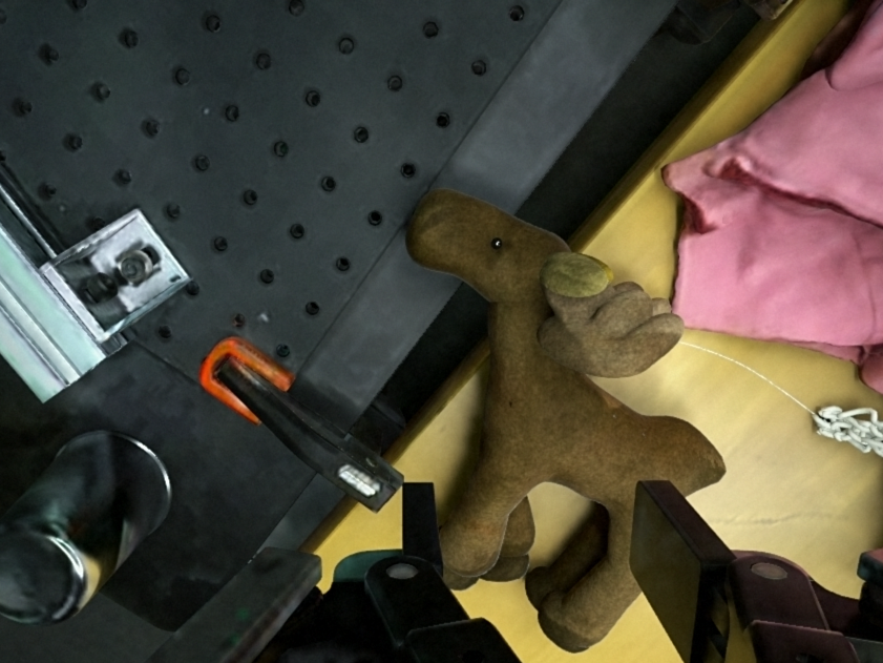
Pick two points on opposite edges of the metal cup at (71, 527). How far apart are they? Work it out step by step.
Real span: about 5.4 cm
Opposite edges: (28, 487), (116, 569)
Apparent span = sqrt((116 - 28)^2 + (569 - 487)^2) = 120 px
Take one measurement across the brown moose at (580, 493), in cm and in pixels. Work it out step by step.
Real span: about 19.4 cm
Opposite edges: (551, 232), (598, 642)
Apparent span = sqrt((598 - 551)^2 + (642 - 232)^2) = 413 px
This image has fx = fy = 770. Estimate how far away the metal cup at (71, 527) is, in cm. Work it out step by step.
Depth = focal length * real span / apparent span = 770 * 5.4 / 120 = 34.6 cm
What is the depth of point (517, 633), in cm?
43.0
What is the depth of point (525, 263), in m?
0.317
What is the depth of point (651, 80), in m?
1.012
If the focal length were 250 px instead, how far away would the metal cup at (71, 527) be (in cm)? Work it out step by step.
Depth = focal length * real span / apparent span = 250 * 5.4 / 120 = 11.2 cm
